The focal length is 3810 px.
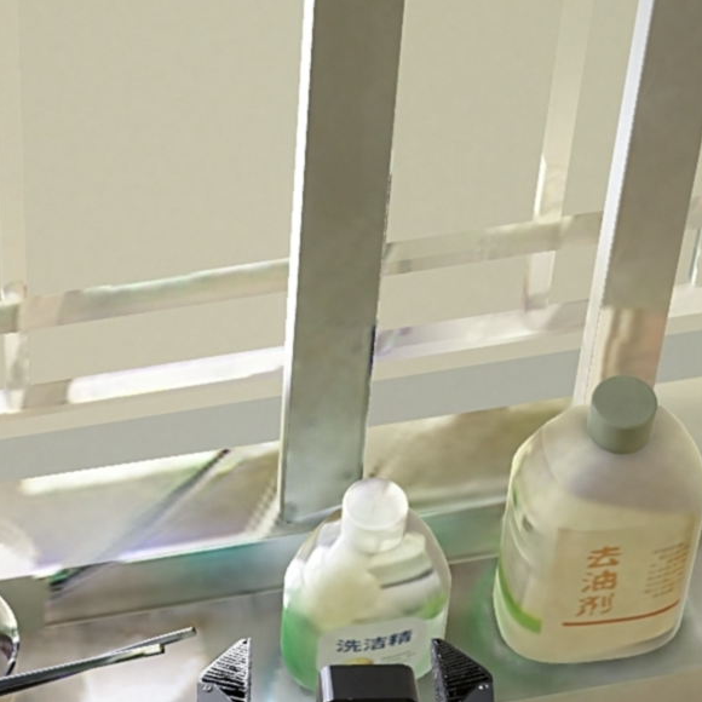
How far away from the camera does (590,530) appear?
2.080 metres

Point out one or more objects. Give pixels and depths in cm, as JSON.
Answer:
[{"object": "chopstick", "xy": [149, 650], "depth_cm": 199.3}]

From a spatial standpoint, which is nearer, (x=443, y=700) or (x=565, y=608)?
(x=443, y=700)

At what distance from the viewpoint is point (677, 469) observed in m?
2.071

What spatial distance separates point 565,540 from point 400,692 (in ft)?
1.135

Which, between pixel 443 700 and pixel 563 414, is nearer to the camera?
pixel 443 700

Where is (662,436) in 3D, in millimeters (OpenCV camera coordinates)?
(169, 46, 2071)

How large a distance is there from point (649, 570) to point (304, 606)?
0.193 m

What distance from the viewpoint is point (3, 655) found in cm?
213.0

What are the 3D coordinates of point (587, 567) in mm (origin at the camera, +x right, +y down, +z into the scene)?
(131, 120, 2106)

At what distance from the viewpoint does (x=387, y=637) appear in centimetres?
212.4

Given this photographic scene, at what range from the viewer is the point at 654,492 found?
2.070 m

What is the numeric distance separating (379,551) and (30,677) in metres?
0.203

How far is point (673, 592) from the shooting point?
215.2 centimetres

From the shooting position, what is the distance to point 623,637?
217.3 centimetres

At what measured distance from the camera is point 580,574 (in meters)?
2.112

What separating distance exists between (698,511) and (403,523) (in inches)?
6.49

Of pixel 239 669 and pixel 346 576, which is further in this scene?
pixel 346 576
